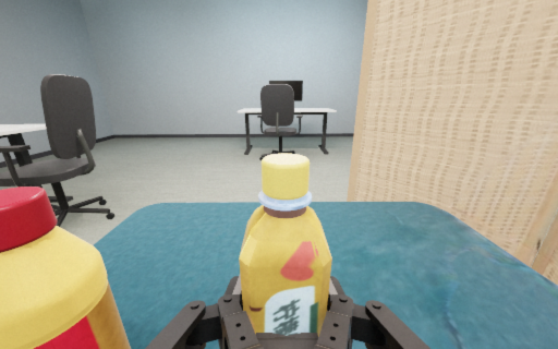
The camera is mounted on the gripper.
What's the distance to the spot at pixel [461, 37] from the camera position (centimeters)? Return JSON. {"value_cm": 53.7}
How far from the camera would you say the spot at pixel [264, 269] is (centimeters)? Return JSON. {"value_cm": 12.8}
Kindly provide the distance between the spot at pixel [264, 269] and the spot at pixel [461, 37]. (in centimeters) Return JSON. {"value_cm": 71.9}
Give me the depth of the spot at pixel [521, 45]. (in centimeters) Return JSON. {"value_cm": 46.6}
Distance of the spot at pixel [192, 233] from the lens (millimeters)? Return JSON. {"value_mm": 412}
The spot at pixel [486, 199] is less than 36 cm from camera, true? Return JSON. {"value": false}
